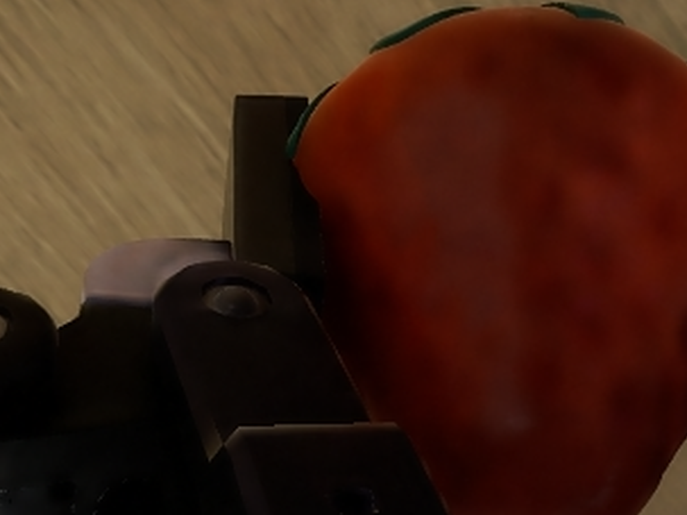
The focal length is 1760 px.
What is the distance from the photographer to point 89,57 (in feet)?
0.95

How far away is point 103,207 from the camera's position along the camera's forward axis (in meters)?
0.30

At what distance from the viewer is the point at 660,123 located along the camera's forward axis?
5.69 inches

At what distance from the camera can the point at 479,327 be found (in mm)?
134

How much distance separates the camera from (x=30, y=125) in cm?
29.6

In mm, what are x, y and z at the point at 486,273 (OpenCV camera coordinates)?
(11, 1, 136)

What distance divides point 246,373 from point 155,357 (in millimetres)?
10

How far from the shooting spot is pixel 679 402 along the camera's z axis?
0.14 meters

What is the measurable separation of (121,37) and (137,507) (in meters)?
0.17

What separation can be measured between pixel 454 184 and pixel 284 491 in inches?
1.80

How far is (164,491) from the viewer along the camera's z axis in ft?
0.42

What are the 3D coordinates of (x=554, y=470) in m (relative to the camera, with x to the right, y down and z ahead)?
(0.015, 0.015, 0.128)

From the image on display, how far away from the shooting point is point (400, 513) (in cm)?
10.1

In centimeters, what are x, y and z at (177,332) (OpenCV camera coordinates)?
(-1.2, 0.5, 12.3)

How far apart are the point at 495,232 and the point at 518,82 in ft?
0.04

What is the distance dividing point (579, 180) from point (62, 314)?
0.618 feet

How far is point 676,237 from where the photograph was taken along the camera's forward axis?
0.14 m
